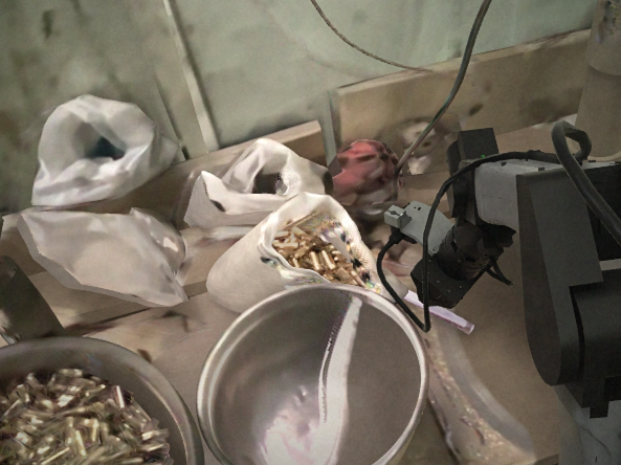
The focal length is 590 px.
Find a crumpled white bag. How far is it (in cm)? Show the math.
Pixel: (97, 252)
Opposite edges: (35, 261), (185, 255)
Apparent span = √((185 - 35)² + (261 - 255)²) = 150 px
True span ≈ 19.8 cm
Distance from the camera = focal length × true span / apparent span = 590 × 19.8 / 150 = 77.9 cm
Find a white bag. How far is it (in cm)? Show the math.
Pixel: (110, 157)
Opposite edges: (101, 199), (114, 100)
Apparent span = √((114 - 101)² + (199 - 100)²) = 100 px
True span ≈ 13.9 cm
Distance from the camera = focal length × true span / apparent span = 590 × 13.9 / 100 = 82.0 cm
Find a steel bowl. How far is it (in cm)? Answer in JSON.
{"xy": [293, 398], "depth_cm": 74.6}
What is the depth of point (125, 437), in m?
0.603
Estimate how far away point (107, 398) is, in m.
0.632
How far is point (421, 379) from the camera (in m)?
0.586
